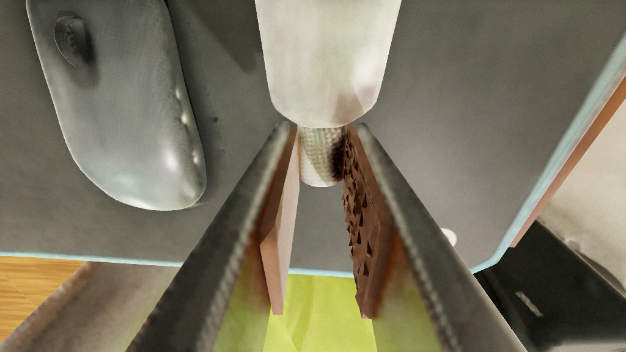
Prompt: How much should the hand move in the plane perpendicular to the gripper's axis to point right at the grey mouse near (134,43)? Round it.
Response: 8 cm left, 3 cm up

Prompt: From the fingertips, how far forward (along the gripper axis) is the grey mouse near (134,43)? Round it.
Response: roughly 3 cm

